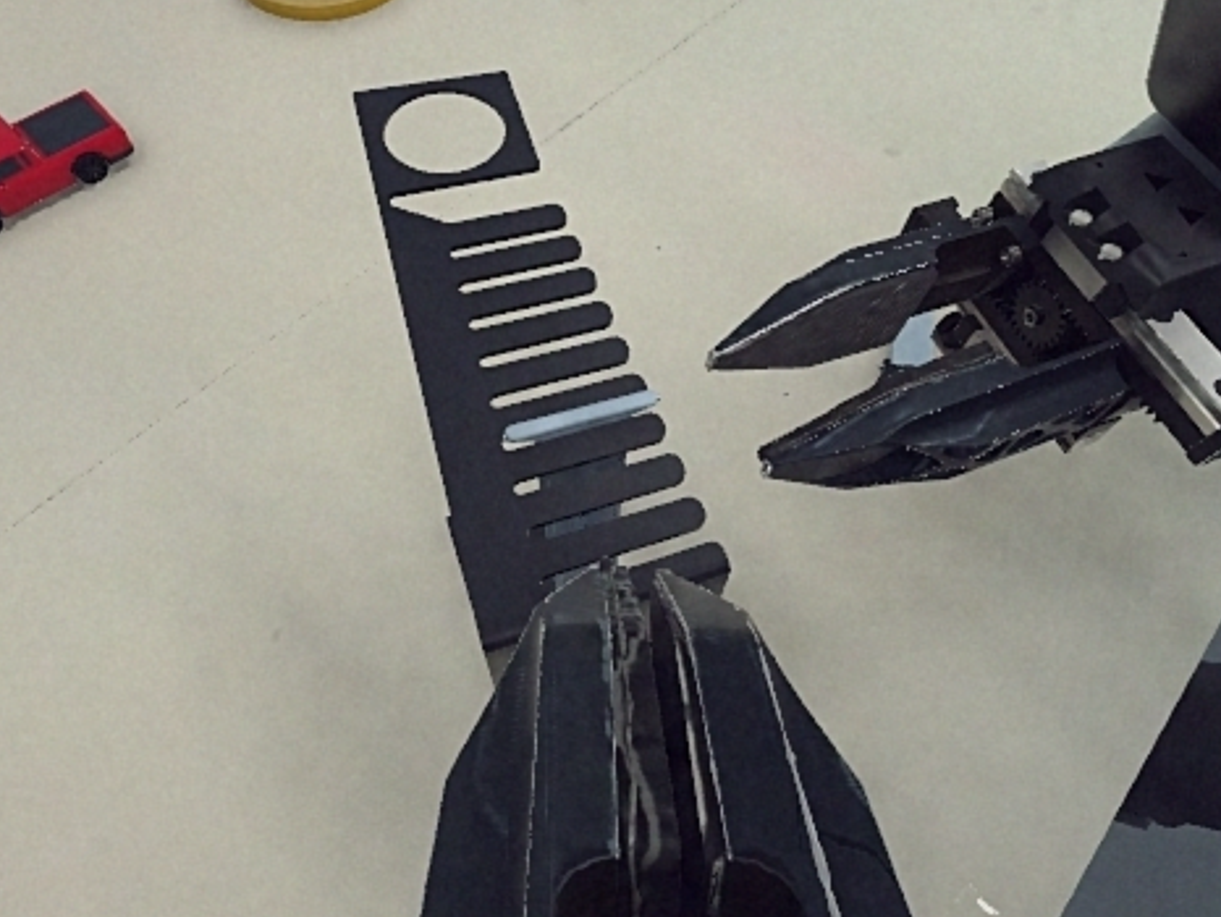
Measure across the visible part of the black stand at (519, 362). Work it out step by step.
Actual span ≈ 4.2 cm
Opposite edges: (422, 390), (618, 335)
Apparent span = √((618 − 422)² + (390 − 335)²) = 204 px
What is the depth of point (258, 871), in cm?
27.2
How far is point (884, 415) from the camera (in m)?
0.154
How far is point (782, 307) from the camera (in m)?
0.168
